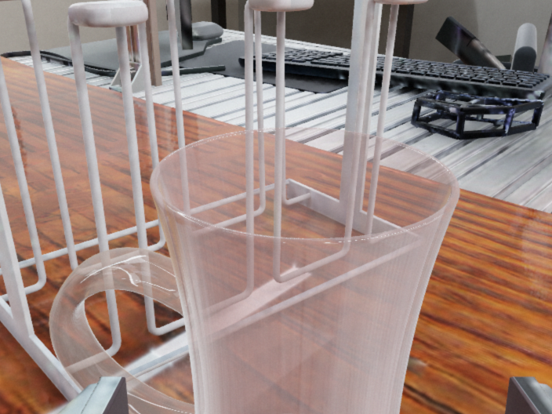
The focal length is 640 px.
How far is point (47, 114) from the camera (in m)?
0.32
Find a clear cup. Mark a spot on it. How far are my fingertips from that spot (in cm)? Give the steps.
Where the fingertips would meet: at (313, 374), depth: about 17.8 cm
Clear cup: at (310, 301), depth: about 15.1 cm
Ahead = object depth - fingertip depth = 15.1 - 17.8 = -2.7 cm
Right of the fingertips: about -0.2 cm
Down from the fingertips: about -2.1 cm
Total distance = sqrt(ahead^2 + right^2 + down^2) = sqrt((-2.7)^2 + (-0.2)^2 + (-2.1)^2) = 3.4 cm
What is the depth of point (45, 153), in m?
0.57
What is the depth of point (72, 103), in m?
0.71
